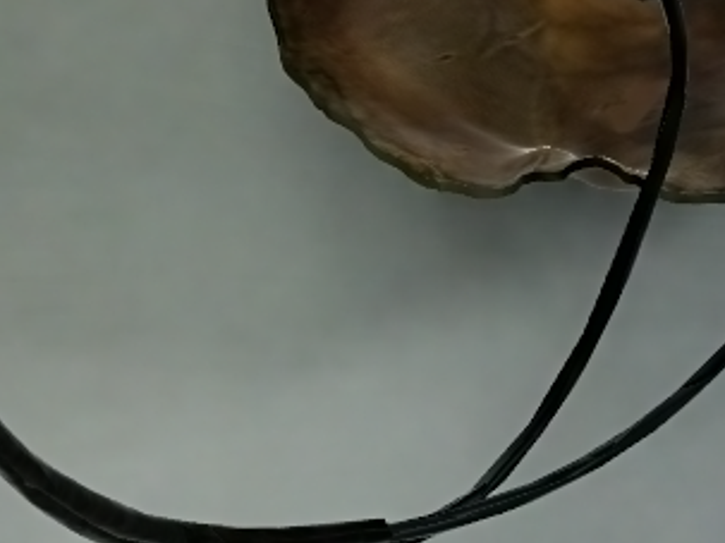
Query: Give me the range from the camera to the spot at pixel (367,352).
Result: 1.87 metres
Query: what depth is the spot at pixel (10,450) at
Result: 1.52 metres
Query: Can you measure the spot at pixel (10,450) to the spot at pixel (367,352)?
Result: 0.36 metres
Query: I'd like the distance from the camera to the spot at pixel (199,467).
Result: 1.85 metres
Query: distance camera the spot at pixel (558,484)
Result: 1.72 metres
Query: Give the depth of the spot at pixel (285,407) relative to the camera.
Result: 1.86 metres
